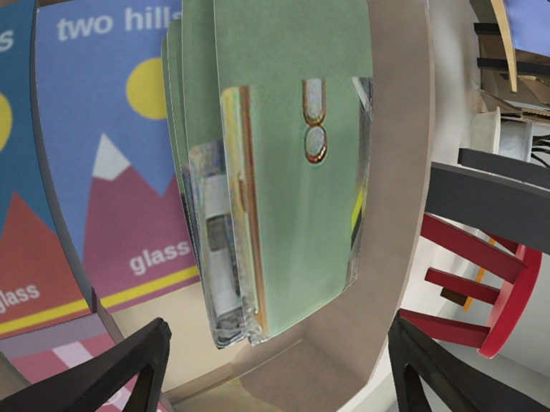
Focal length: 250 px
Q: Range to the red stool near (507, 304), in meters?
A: Roughly 0.276 m.
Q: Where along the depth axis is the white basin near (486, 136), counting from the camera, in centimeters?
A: About 59.4 cm.
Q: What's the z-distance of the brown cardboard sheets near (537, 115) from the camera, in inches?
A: It's roughly 19.4 in from the lens.
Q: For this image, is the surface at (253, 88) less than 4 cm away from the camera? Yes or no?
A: No
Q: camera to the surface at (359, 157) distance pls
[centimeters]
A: About 14.0 cm.
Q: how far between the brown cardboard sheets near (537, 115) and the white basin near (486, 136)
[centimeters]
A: Looks like 25.9 cm.
